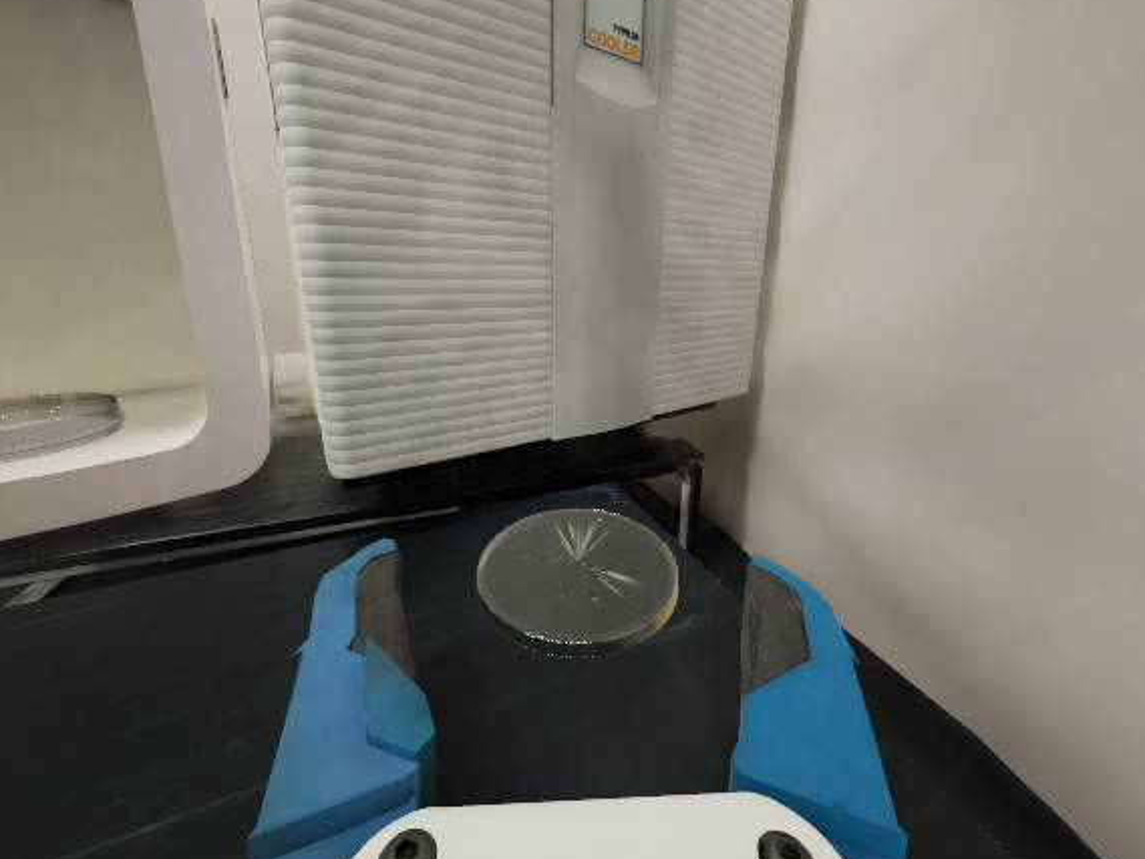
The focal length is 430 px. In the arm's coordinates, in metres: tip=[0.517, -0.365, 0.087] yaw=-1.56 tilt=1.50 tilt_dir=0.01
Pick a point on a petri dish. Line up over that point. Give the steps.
Petri dish: at (600, 588)
Going straight down, the gripper lands at: (577, 640)
Gap right in the image ≈ 0.010 m
Gap up in the image ≈ 0.028 m
Image right, in the arm's axes = (cos(yaw), sin(yaw)) = (cos(-1.56), sin(-1.56)) = (0.011, -1.000)
Image up, in the arm's axes = (-sin(yaw), cos(yaw)) = (1.000, 0.011)
Move = gap right × image right + gap up × image up = 0.010 × (0.011, -1.000) + 0.028 × (1.000, 0.011) = (0.028, -0.010) m
Target = tip + move = (0.517, -0.365) + (0.028, -0.010) = (0.545, -0.375) m
Length of the move = √(0.028² + (-0.010)²) = 0.030 m
Lined up already (within 0.02 m)? 0.030 ≥ 0.02, so no
